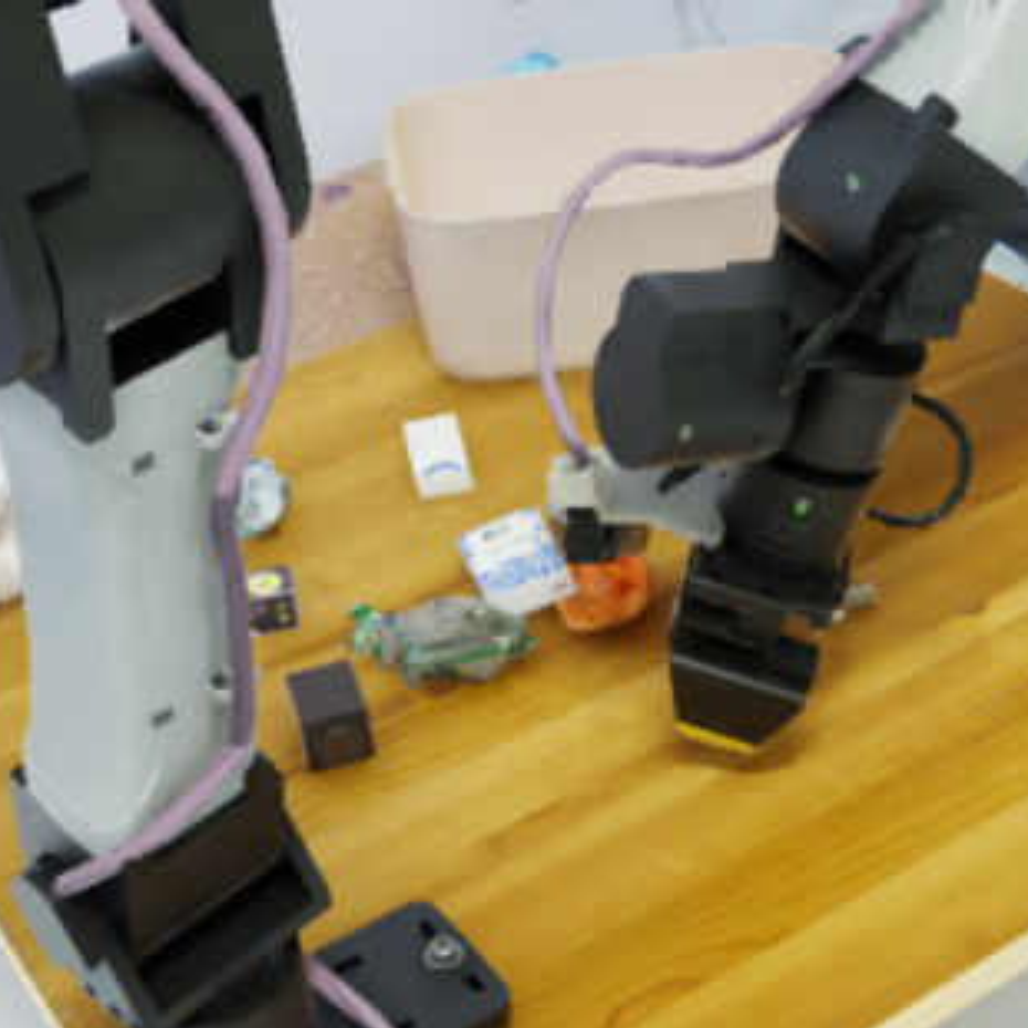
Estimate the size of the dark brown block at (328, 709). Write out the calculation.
True span ≈ 4.9 cm
Endpoints: (317, 666), (343, 765)
Span in the image = √((343 − 317)² + (765 − 666)²) = 102 px
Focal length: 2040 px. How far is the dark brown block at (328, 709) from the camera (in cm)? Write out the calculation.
Depth = focal length × true span ÷ span in the image = 2040 × 4.9 ÷ 102 = 98.0 cm
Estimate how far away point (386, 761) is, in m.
0.917
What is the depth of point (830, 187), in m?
0.767
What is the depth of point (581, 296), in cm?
113.8
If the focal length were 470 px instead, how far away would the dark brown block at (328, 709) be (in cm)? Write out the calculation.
Depth = focal length × true span ÷ span in the image = 470 × 4.9 ÷ 102 = 22.6 cm
